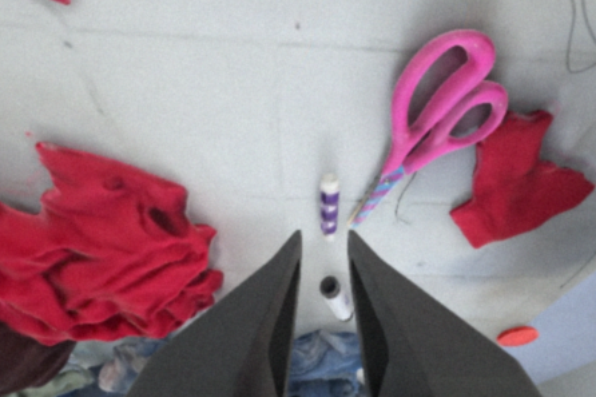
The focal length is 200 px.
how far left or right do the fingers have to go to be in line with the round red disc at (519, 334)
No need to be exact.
right by 10 inches

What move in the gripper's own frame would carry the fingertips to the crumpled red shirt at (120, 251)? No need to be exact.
left by 6 inches; down by 1 inch; forward by 1 inch

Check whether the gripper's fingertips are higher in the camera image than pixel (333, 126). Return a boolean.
false

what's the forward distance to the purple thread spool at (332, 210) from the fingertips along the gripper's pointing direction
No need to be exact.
roughly 1 inch

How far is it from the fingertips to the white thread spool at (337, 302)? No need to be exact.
roughly 5 inches

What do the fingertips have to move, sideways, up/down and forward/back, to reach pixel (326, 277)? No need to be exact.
right by 0 inches; down by 4 inches; forward by 2 inches

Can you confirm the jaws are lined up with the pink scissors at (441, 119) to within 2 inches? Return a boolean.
false

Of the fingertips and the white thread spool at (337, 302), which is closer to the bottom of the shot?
the white thread spool at (337, 302)

